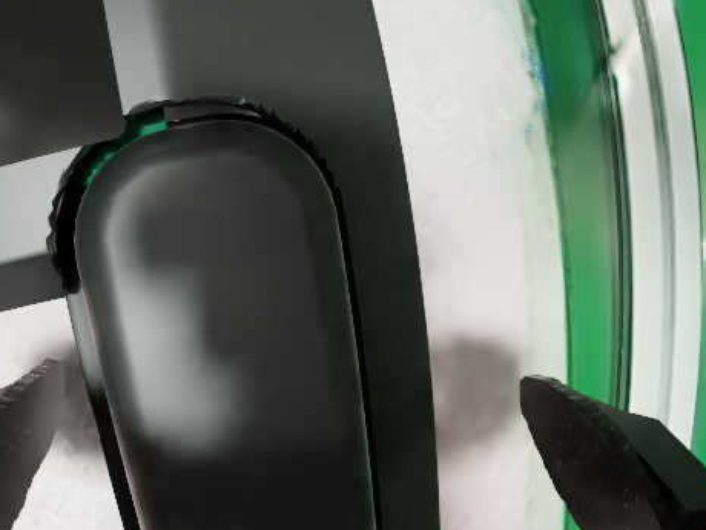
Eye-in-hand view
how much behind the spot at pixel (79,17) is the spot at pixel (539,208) around 4.3 inches
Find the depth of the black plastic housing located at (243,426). around 3.7 inches
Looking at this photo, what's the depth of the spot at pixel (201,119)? around 4.4 inches
